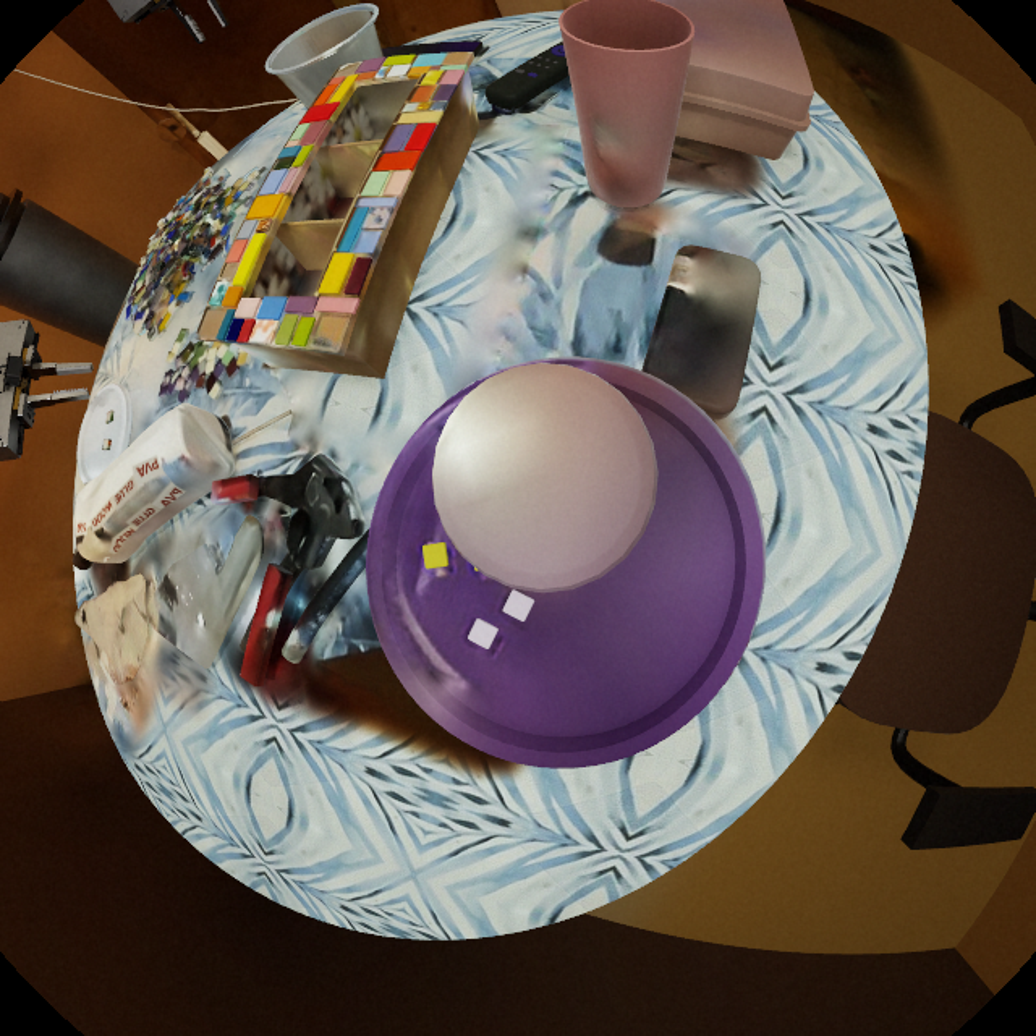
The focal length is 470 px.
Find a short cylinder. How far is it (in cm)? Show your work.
Location: (536, 465)
Opposite edges: (502, 584), (587, 372)
Size in pixels = √((587 − 502)² + (584 − 372)²) = 228 px
True size ≈ 8.1 cm
Distance from the camera = focal length × true size / size in pixels = 470 × 8.1 / 228 = 16.7 cm
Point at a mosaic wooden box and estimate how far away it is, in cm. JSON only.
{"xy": [384, 165], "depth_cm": 23.3}
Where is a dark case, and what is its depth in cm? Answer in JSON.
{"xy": [713, 335], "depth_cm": 26.0}
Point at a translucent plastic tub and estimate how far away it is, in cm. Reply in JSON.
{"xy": [334, 36], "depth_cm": 26.3}
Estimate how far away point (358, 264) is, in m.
0.23
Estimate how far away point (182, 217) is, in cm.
36.8
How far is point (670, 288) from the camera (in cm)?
26.6
